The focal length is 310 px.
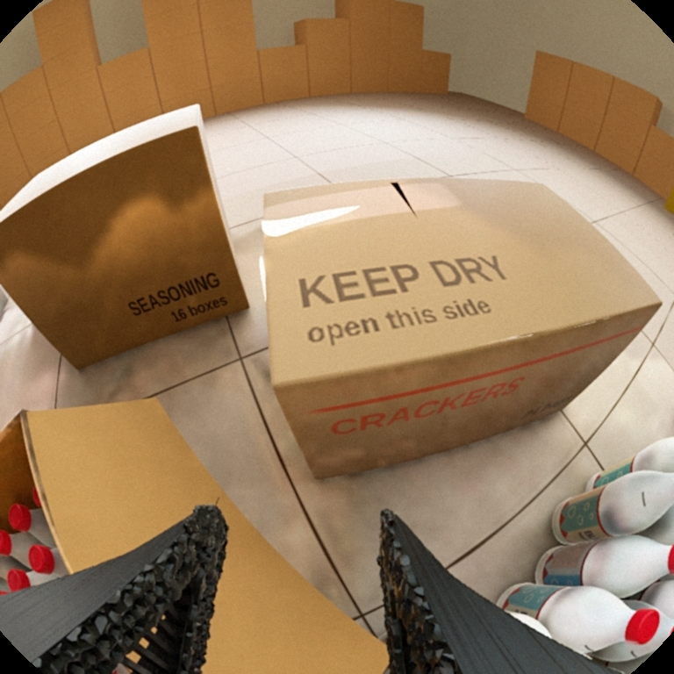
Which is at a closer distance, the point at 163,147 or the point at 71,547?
the point at 71,547

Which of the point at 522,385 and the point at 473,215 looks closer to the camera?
the point at 522,385

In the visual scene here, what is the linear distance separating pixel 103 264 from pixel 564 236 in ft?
1.94

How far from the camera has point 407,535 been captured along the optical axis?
2.41 inches

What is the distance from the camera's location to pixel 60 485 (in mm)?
139

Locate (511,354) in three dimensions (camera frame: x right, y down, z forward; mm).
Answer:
(118, 12, 187)

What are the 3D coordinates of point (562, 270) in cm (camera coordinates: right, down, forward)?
(19.9, -5.9, 21.8)

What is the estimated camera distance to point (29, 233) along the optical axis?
0.25 metres

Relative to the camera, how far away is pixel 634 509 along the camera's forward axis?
162mm

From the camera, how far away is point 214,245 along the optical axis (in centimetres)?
41.7

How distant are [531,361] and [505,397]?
6.5 centimetres

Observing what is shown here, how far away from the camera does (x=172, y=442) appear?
0.825 feet

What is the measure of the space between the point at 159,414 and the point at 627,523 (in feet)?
1.62

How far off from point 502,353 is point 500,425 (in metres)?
0.20

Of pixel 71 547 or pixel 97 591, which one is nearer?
pixel 97 591

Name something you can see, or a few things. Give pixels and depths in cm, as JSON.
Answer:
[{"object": "large white bottle", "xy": [604, 506], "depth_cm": 20.3}, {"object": "closed brown carton", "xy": [445, 333], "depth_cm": 18.1}]

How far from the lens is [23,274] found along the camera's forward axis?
0.928 ft

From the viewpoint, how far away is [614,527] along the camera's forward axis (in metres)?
0.18
